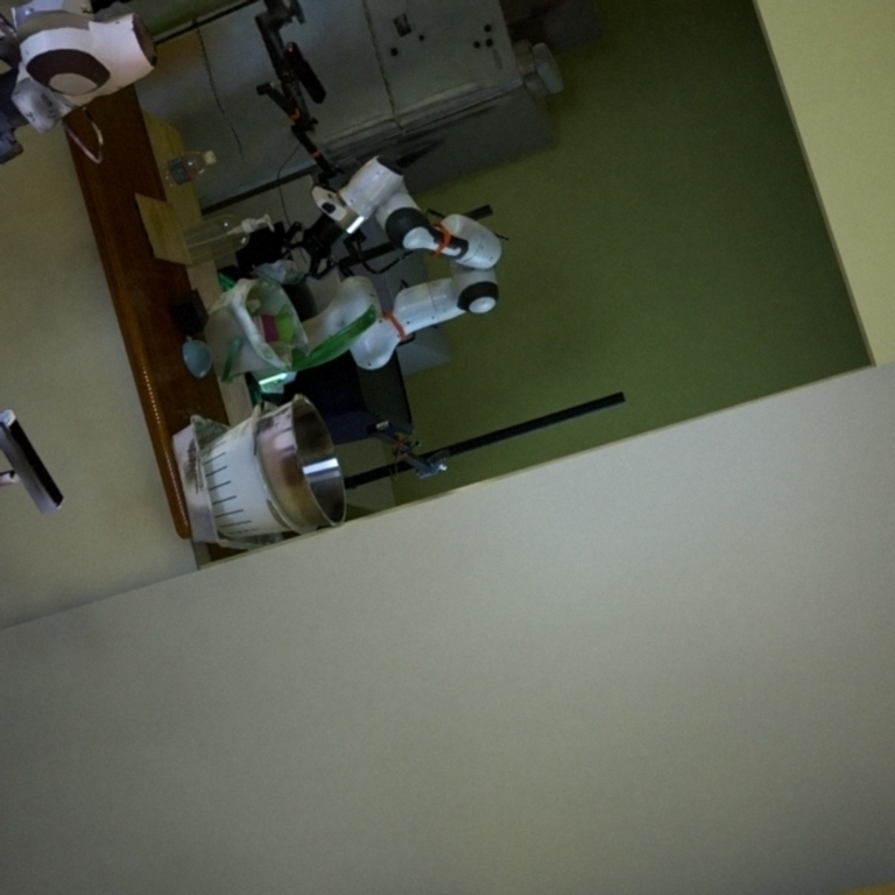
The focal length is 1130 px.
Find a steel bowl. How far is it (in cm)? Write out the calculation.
Location: (295, 466)
Edge pixels: (281, 406), (320, 525)
Size in pixels = sqrt((320 - 281)^2 + (525 - 406)^2) = 125 px
Physical size: about 22.5 cm
Depth = focal length * physical size / size in pixels = 1130 * 22.5 / 125 = 203.4 cm
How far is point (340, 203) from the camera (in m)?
2.538
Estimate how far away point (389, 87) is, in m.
4.337
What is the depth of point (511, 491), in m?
1.913
